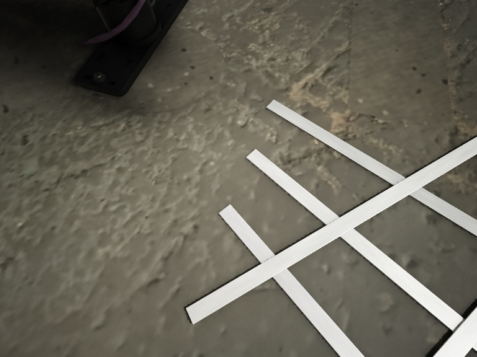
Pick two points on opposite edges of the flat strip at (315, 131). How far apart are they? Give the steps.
True size ≈ 15.7 cm
Endpoints: (269, 104), (399, 182)
Size in pixels = √((399 − 269)² + (182 − 104)²) = 152 px
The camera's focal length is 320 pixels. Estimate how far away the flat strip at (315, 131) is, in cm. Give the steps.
Distance from the camera = focal length × true size ÷ size in pixels = 320 × 15.7 ÷ 152 = 33.1 cm
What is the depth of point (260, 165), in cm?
32.2
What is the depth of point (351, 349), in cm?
24.3
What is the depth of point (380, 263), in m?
0.27
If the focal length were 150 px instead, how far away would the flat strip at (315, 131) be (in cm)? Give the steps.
Distance from the camera = focal length × true size ÷ size in pixels = 150 × 15.7 ÷ 152 = 15.5 cm
